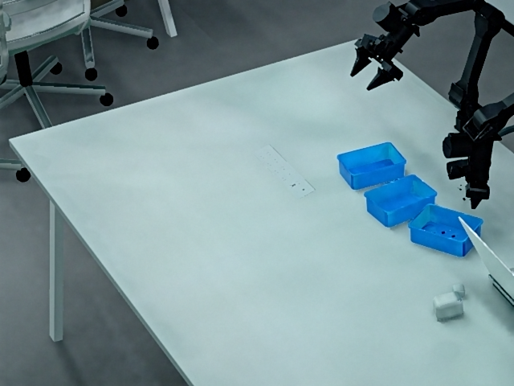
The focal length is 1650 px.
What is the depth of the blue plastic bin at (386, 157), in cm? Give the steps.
Actual span ≈ 18.6 cm
Edge pixels: (339, 174), (403, 158)
Apparent span = √((403 − 339)² + (174 − 158)²) = 66 px
Depth = focal length × actual span / apparent span = 1650 × 18.6 / 66 = 465.0 cm
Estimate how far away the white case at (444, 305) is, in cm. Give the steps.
Actual span ≈ 7.6 cm
Edge pixels: (432, 309), (462, 301)
Apparent span = √((462 − 432)² + (309 − 301)²) = 31 px
Depth = focal length × actual span / apparent span = 1650 × 7.6 / 31 = 404.5 cm
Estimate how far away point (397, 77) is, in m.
4.52
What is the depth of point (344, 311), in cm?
417.5
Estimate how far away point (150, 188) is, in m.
4.71
